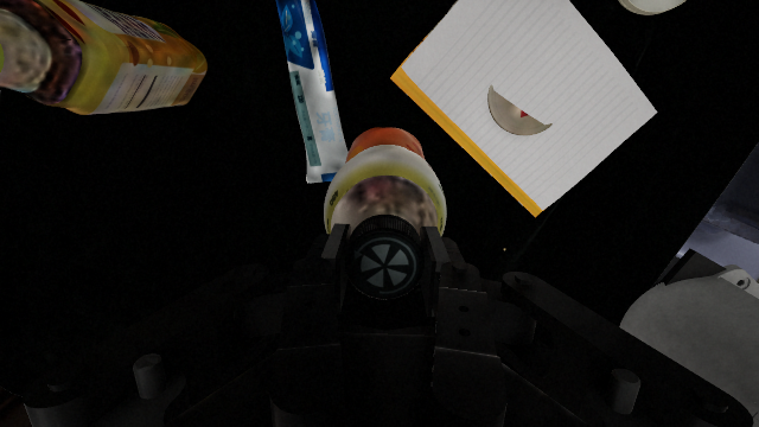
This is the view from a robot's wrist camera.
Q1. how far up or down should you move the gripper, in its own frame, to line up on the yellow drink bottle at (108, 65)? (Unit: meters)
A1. 0.080 meters up

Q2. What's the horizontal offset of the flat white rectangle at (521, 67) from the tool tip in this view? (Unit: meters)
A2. 0.123 meters right

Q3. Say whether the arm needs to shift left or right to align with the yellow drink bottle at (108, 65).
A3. left

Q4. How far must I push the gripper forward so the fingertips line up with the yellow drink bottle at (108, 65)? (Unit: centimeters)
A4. approximately 9.6 centimeters

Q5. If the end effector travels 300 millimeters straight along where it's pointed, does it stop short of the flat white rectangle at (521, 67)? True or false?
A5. false

